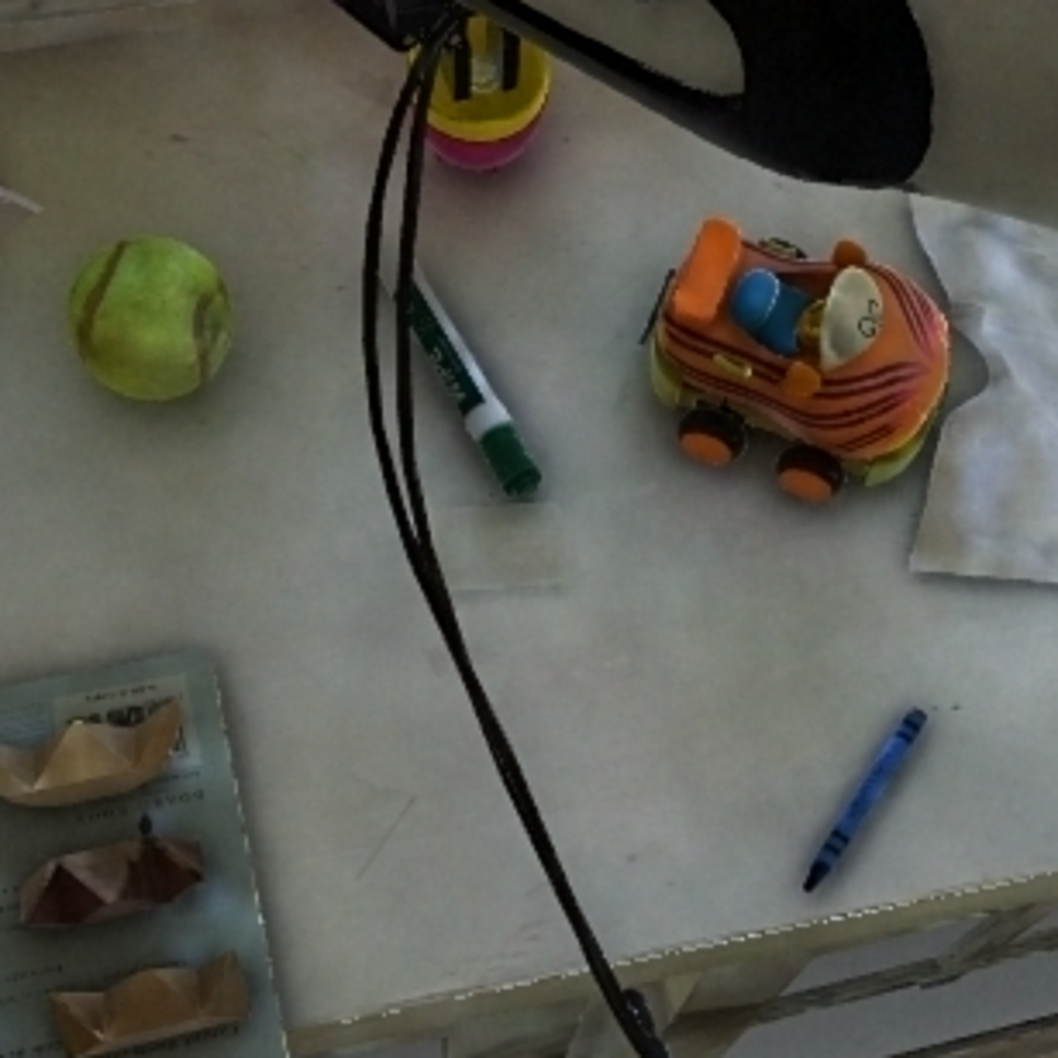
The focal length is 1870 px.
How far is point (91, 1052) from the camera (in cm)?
64.2
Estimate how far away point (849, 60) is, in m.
0.34
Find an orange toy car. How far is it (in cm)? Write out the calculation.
Pixel: (787, 370)
Edge pixels: (655, 306), (940, 411)
Apparent size = sqrt((940 - 655)^2 + (411 - 306)^2) = 304 px
Physical size: about 12.2 cm
Depth = focal length * physical size / apparent size = 1870 * 12.2 / 304 = 75.0 cm
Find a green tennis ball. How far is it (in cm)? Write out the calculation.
Pixel: (180, 308)
Edge pixels: (89, 256), (209, 377)
Apparent size = sqrt((209 - 89)^2 + (377 - 256)^2) = 170 px
Physical size: about 6.3 cm
Depth = focal length * physical size / apparent size = 1870 * 6.3 / 170 = 69.3 cm
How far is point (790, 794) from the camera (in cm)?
71.5
